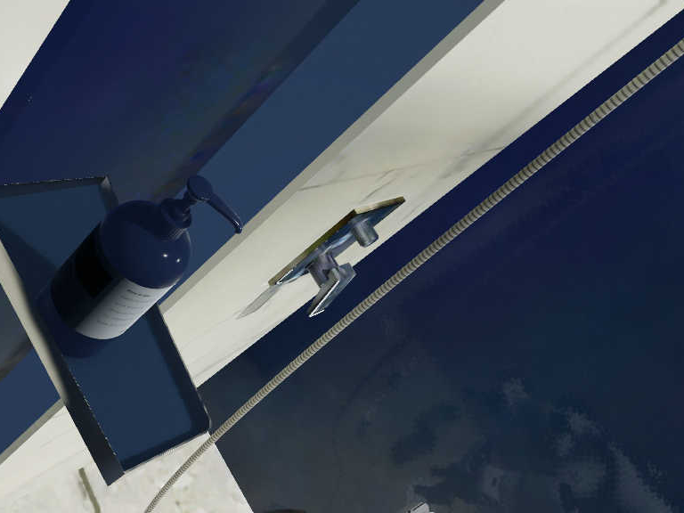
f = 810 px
Input: What's the distance to the bottle shelf near x=138, y=427 from the camera position?
Output: approx. 0.65 m
Input: What's the distance to the shower mixer near x=342, y=239 from the camera position?
Output: approx. 1.08 m
Input: What's the distance to the silver shower hose near x=503, y=190 from the camera position?
Output: approx. 1.07 m
Input: What's the distance to the pump bottle near x=101, y=302 from the camera position?
Output: approx. 0.59 m
Input: What's the distance to the spot at pixel x=562, y=215 from the camera position?
Output: approx. 1.46 m
Input: What's the distance to the spot at pixel x=637, y=189 from the camera position?
Output: approx. 1.38 m
